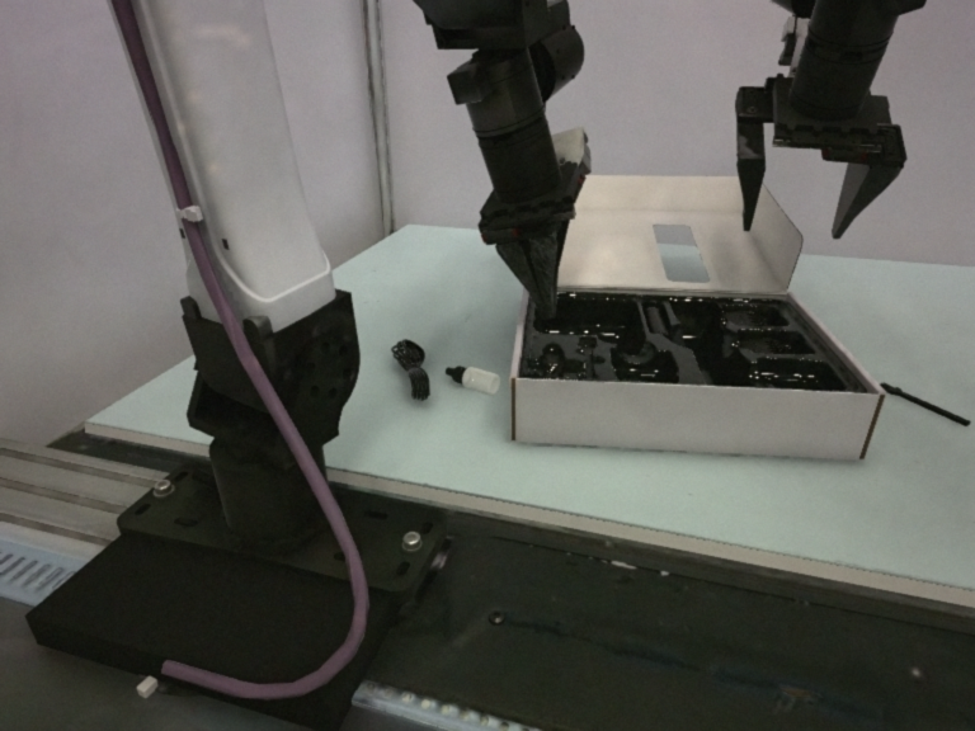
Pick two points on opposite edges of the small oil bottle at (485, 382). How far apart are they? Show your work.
Physical size ≈ 3.4 cm
Endpoints: (463, 375), (498, 386)
Size in pixels = √((498 - 463)² + (386 - 375)²) = 37 px
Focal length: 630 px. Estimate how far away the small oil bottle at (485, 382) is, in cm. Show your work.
Distance = focal length · physical size / size in pixels = 630 · 3.4 / 37 = 57.9 cm
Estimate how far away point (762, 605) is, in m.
0.361
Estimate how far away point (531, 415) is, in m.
0.498
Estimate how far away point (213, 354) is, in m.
0.341
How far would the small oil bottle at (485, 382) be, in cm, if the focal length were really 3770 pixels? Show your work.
Distance = focal length · physical size / size in pixels = 3770 · 3.4 / 37 = 346.4 cm
